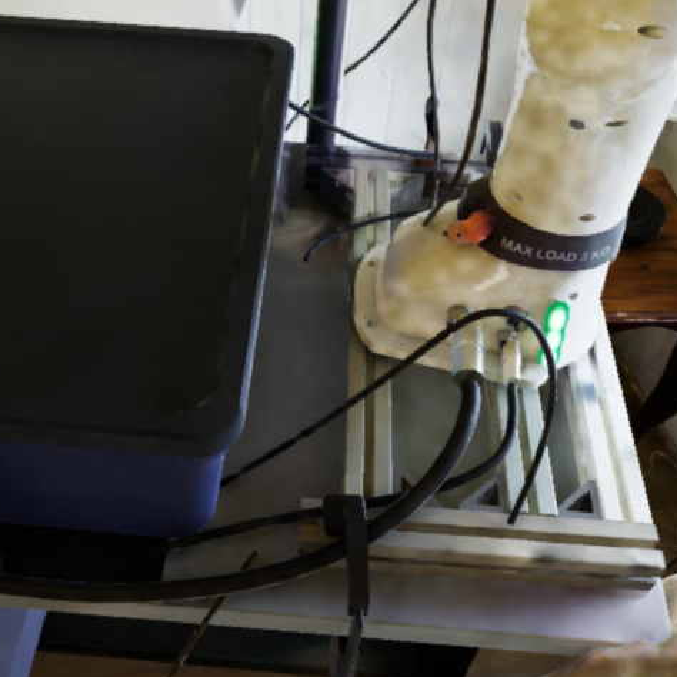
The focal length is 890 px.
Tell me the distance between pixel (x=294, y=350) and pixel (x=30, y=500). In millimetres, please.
292
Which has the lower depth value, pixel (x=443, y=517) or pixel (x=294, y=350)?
pixel (x=443, y=517)
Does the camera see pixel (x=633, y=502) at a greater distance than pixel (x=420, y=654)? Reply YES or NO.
NO
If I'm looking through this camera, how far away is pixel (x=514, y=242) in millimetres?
715
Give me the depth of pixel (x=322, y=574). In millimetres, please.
688
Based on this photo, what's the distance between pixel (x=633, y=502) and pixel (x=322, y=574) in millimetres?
251
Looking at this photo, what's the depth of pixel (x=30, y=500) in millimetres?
650
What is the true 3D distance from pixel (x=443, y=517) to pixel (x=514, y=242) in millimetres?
224
